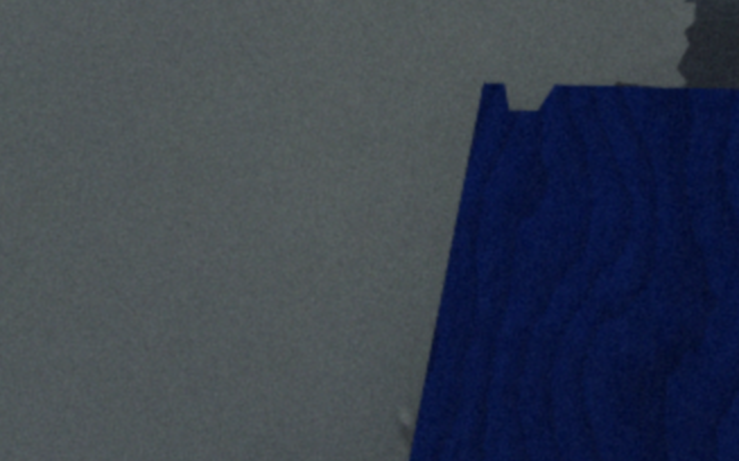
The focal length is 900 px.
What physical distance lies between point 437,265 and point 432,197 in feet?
0.077

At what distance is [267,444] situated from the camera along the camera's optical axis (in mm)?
232

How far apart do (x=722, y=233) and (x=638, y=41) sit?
0.142 metres

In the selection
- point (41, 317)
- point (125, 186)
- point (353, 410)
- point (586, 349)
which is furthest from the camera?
point (125, 186)

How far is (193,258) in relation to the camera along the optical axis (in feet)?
0.884

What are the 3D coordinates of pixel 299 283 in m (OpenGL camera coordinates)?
(-0.020, -0.015, -0.257)

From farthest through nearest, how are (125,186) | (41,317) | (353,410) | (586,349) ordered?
1. (125,186)
2. (41,317)
3. (353,410)
4. (586,349)

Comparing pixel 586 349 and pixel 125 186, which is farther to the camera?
pixel 125 186

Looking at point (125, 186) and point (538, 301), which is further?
point (125, 186)

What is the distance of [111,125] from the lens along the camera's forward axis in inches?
12.17

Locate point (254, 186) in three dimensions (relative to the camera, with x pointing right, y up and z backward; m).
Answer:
(-0.036, 0.014, -0.281)

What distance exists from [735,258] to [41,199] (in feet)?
0.724

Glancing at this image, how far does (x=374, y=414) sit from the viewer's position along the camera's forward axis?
23.1 centimetres

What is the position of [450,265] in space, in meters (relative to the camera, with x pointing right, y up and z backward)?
(0.014, -0.006, -0.165)

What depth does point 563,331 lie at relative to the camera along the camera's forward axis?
0.504 feet

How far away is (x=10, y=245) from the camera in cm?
28.6

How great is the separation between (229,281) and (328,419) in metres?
0.054

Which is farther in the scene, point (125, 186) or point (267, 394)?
point (125, 186)

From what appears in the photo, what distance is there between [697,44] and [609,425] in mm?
173

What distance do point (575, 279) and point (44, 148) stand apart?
0.215 meters

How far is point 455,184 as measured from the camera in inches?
10.51

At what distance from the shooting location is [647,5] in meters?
0.293

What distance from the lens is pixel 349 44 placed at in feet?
1.016
